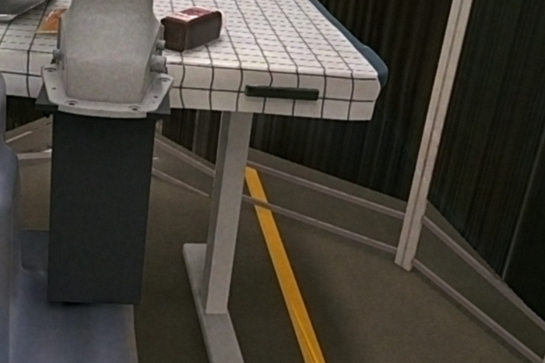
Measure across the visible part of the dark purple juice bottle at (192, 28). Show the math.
Actual size ≈ 7.0 cm
Opposite edges: (186, 9), (198, 47)
Size in pixels = √((198 - 186)² + (47 - 9)²) = 40 px
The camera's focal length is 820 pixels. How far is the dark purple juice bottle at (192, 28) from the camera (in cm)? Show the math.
Depth = focal length × actual size / size in pixels = 820 × 7.0 / 40 = 143.5 cm
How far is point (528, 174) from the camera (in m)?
1.85
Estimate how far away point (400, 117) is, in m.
2.16
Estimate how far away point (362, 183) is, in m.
2.27
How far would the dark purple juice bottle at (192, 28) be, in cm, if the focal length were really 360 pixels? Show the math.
Depth = focal length × actual size / size in pixels = 360 × 7.0 / 40 = 63.0 cm
